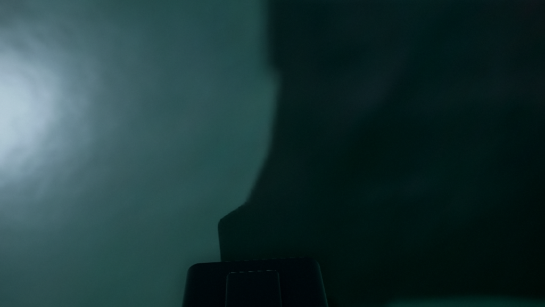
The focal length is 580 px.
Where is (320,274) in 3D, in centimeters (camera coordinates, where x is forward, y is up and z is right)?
(11.0, -2.3, 0.9)

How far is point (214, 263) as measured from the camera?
0.369 ft

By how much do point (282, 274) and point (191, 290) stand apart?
0.055ft

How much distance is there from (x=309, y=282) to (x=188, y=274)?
0.02 meters

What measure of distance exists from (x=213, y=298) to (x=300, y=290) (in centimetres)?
1.5

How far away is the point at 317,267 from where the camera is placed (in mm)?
111

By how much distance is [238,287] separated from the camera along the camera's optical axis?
101 mm

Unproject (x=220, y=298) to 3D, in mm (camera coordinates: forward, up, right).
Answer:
(102, -25, -9)

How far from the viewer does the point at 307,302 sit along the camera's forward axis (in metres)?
0.10

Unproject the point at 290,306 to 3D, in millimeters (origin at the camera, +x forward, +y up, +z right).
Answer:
(99, -26, 3)

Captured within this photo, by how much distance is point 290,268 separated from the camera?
110mm

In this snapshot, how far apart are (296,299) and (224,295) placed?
0.50 inches

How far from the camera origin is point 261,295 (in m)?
0.10

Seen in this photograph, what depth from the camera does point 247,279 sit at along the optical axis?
103 millimetres

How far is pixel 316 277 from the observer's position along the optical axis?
0.11m

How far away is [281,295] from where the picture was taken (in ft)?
0.34

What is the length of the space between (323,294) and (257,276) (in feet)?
0.04
